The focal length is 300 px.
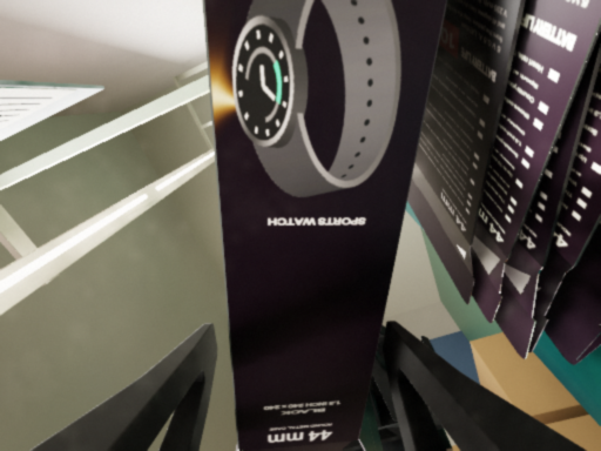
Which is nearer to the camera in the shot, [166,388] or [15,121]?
[166,388]

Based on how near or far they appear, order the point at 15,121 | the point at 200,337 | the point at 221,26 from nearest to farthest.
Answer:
the point at 221,26
the point at 200,337
the point at 15,121

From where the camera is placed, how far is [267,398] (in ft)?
0.284

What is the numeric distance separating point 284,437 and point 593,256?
0.116 m

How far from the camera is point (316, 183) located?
6.1 centimetres

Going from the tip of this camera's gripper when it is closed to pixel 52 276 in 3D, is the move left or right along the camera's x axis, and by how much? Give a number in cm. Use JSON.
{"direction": "left", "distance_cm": 80.1}

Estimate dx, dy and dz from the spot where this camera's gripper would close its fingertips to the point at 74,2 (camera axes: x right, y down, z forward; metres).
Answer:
(-0.891, -0.916, 1.080)

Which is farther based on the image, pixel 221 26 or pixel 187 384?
pixel 187 384

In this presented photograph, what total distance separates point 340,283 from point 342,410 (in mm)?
48

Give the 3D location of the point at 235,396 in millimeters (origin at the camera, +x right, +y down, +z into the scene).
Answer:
(-18, 48, 85)

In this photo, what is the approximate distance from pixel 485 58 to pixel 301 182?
0.171 feet

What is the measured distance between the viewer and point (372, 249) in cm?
6.9

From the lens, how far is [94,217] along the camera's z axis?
1.217m

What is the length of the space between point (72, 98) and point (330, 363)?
57.9 cm

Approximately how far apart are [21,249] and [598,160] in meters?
1.281

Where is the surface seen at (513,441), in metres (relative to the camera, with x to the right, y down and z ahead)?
(0.036, 0.036, 0.050)

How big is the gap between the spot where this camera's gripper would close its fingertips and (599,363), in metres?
0.143

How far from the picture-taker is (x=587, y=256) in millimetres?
101

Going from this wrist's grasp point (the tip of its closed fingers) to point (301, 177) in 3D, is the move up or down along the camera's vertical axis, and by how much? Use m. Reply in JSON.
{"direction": "up", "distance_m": 0.048}

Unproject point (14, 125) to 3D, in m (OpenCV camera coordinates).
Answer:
(-0.451, -0.158, 0.475)

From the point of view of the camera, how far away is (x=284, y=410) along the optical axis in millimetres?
90

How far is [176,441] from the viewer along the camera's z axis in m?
0.083

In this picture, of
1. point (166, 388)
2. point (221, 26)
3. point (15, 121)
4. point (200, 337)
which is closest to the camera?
point (221, 26)

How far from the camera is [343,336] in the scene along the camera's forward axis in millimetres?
79

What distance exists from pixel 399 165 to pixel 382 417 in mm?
209

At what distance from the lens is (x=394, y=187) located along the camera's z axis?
0.206 ft
